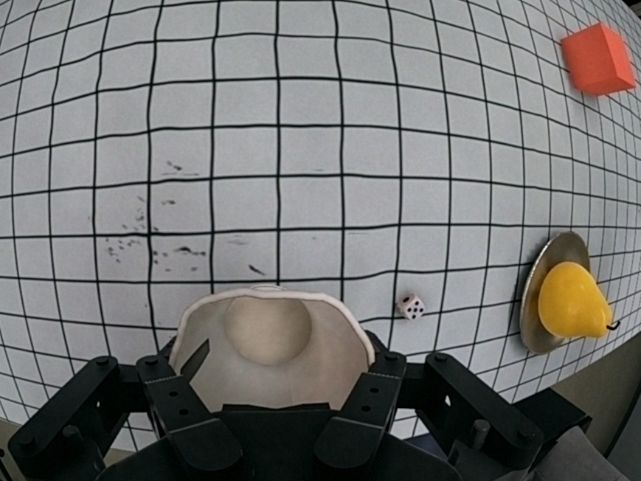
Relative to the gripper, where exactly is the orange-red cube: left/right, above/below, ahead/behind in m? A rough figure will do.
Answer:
0.35 to the right; 0.24 up; 0.07 forward
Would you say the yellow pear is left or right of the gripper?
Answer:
right
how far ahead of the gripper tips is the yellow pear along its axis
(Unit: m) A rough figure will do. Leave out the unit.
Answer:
0.05
